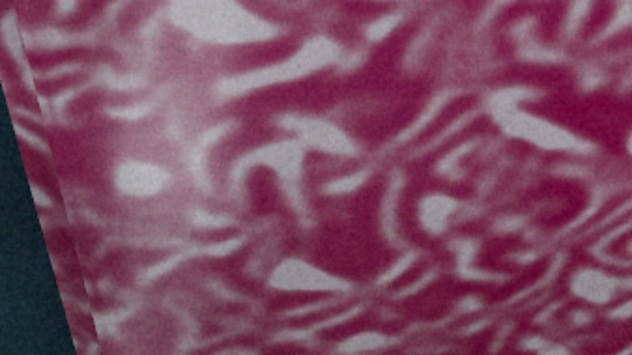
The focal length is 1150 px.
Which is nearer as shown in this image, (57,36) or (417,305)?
(57,36)

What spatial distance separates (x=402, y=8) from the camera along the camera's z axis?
0.087 meters

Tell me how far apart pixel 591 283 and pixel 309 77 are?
0.123 ft

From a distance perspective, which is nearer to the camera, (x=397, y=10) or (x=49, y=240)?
(x=397, y=10)

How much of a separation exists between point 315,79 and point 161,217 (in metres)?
0.022

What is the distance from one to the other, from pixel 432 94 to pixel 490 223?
0.017m

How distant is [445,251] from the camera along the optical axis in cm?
10.8

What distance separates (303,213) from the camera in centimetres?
10.4

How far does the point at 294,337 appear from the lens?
0.385 ft

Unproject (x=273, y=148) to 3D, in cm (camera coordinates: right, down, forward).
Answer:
(-0.4, -0.2, 9.8)

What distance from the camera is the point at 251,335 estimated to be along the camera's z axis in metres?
0.117

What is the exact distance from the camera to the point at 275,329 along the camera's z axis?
0.382ft

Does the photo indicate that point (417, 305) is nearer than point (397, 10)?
No

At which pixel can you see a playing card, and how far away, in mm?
(397, 243), 107 mm

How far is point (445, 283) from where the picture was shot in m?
0.111

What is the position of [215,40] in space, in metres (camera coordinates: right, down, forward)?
(-0.008, -0.011, 0.090)

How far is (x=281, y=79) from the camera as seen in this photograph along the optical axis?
92 millimetres

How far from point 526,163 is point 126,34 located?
0.118 ft
